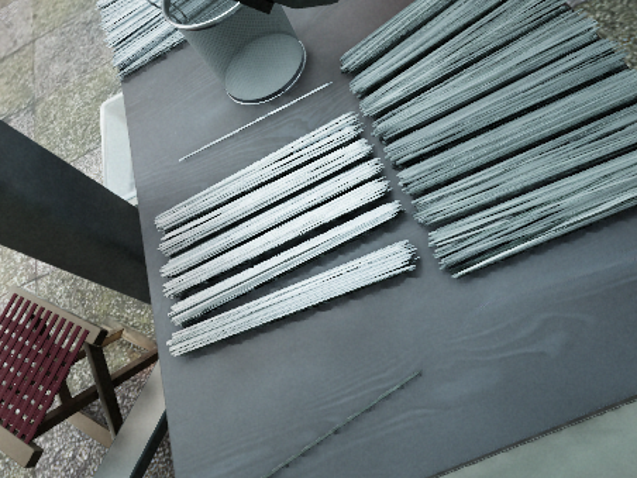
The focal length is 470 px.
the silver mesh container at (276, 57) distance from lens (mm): 693
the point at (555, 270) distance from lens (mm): 496
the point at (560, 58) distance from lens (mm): 594
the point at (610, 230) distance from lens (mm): 491
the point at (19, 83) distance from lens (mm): 1988
